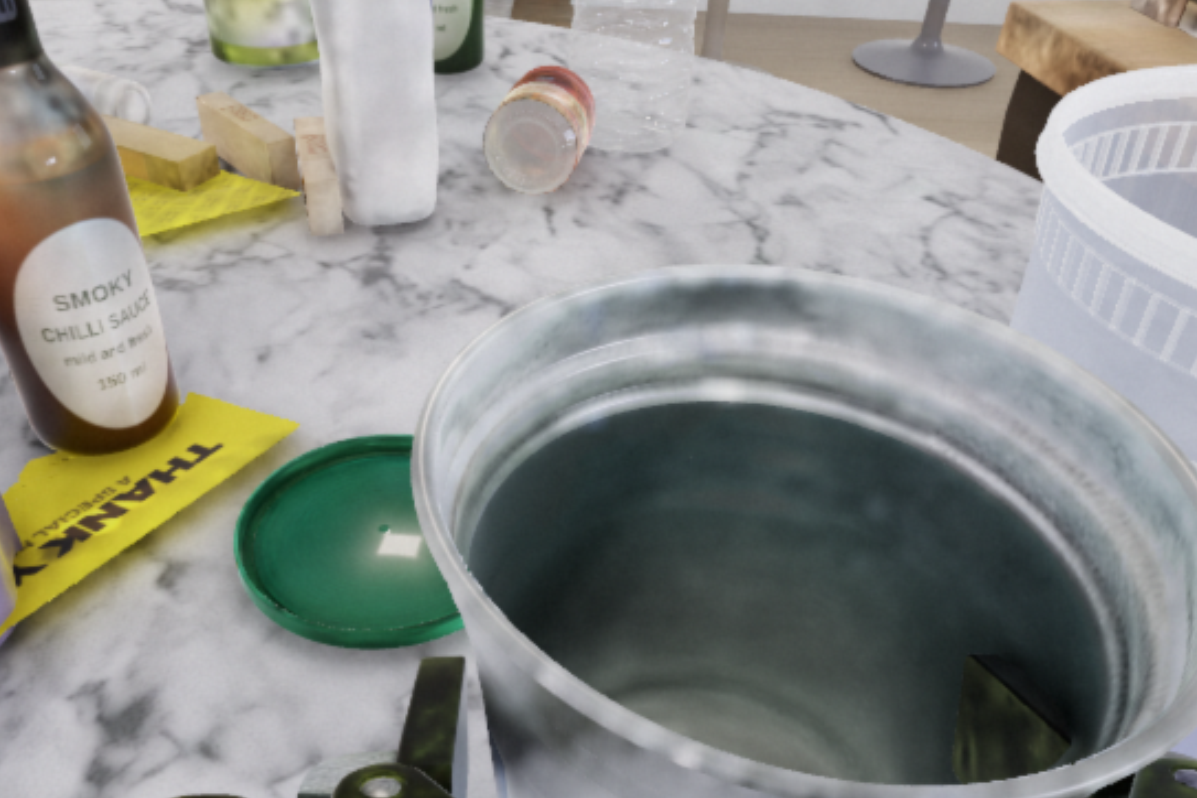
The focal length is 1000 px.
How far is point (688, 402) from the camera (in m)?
0.17
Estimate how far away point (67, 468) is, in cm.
32.3
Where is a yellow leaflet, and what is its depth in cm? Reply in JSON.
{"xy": [124, 501], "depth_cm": 30.7}
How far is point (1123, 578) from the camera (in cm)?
12.9
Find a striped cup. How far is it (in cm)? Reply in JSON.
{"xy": [757, 594], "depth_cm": 19.5}
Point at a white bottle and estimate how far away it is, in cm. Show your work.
Pixel: (371, 73)
Edge pixels: (322, 69), (431, 65)
Size in pixels = sqrt((431 - 322)^2 + (69 - 65)^2) = 109 px
Physical size: about 4.7 cm
Distance from the camera = focal length * physical size / size in pixels = 1000 * 4.7 / 109 = 43.1 cm
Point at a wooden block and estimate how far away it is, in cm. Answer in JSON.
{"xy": [274, 144], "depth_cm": 46.1}
